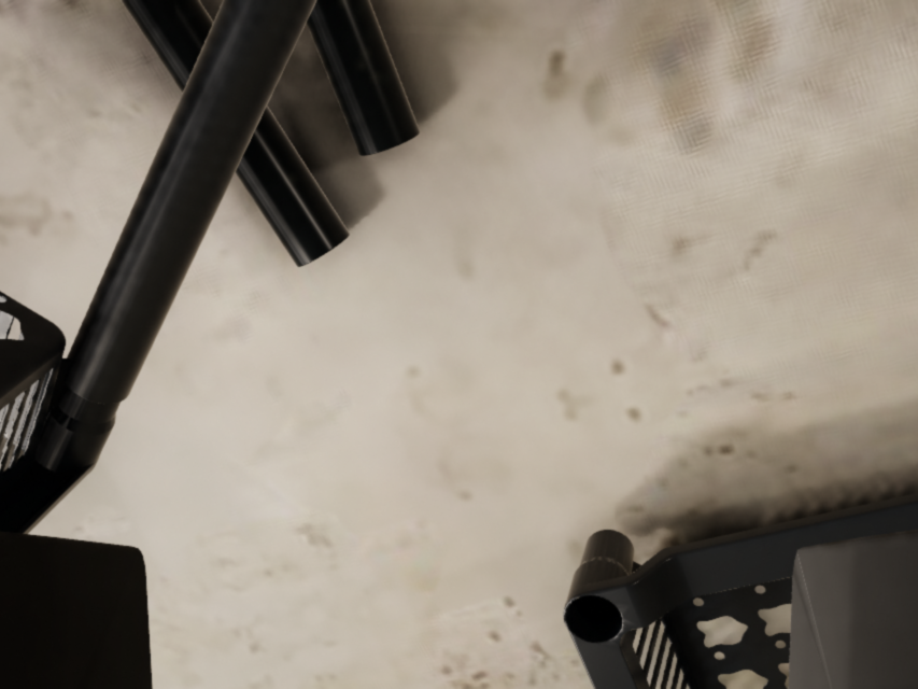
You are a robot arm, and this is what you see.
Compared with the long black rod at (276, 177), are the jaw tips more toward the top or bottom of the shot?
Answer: Bottom
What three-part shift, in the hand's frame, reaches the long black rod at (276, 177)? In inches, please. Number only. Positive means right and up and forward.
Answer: -3, +1, +10
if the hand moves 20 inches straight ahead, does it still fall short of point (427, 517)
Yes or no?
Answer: No
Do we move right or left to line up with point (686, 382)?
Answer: right
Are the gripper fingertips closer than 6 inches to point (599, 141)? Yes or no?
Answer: No
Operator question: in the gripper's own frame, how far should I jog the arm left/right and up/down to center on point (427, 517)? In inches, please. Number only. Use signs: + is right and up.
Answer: -1, -3
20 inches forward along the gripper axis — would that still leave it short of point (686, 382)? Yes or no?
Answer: No
